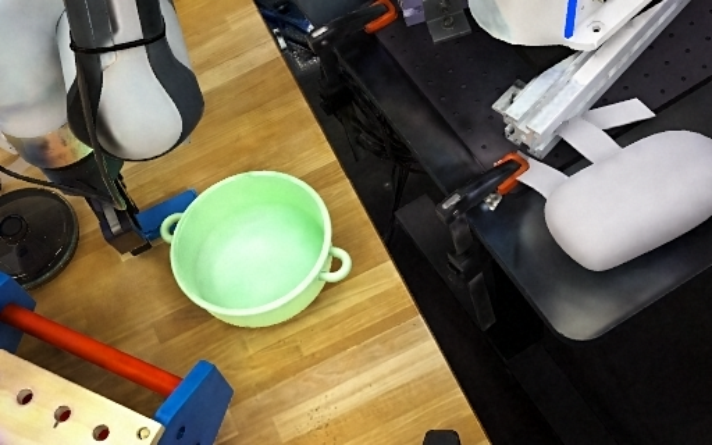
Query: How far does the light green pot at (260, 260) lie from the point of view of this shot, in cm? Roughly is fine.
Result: 103
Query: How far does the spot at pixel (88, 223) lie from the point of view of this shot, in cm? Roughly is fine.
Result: 109
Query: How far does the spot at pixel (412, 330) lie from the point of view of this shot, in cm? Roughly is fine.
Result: 96
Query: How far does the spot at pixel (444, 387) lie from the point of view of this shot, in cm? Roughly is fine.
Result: 93
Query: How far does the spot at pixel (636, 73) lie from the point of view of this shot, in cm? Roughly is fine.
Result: 105
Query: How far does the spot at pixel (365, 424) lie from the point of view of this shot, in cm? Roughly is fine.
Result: 92
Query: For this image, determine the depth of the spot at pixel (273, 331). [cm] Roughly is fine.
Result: 99
